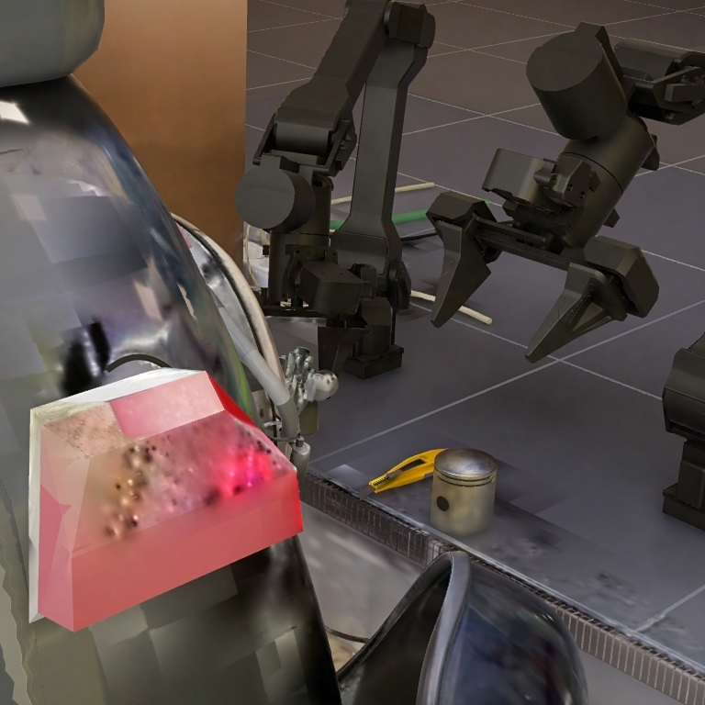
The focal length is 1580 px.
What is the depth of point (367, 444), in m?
1.62
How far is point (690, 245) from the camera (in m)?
2.26
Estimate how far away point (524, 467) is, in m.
1.58
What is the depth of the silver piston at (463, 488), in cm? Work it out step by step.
True size ~ 8.1 cm
Endpoints: (459, 535), (467, 447)
Size in pixels = sqrt((467 - 459)**2 + (535 - 447)**2) = 88 px
Depth = focal length * true size / size in pixels = 1580 * 8.1 / 88 = 145.4 cm
